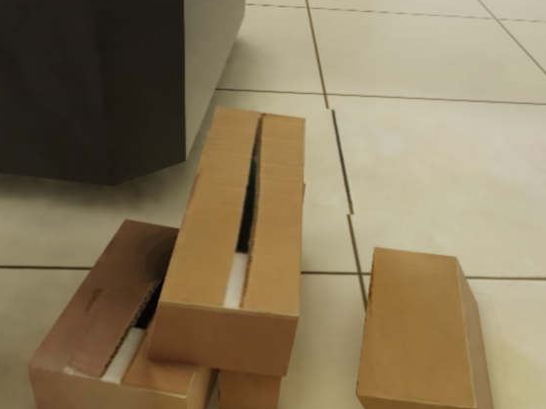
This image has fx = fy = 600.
The distance from the camera to the spot at (195, 262) is 15 inches.
The spot at (11, 5) lies at roughly 20 inches from the camera.
The Euclidean distance from the long brown cardboard container at (249, 308) to the short brown cardboard block at (412, 396) measures 6 inches.
The estimated distance from the spot at (11, 5) to the spot at (195, 262) is 12 inches.
The distance from the camera to the long brown cardboard container at (249, 308) is 14 inches.
The camera's distance to the short brown cardboard block at (412, 396) comes out to 17 inches.
The camera is separated from the spot at (209, 373) by 17 inches.
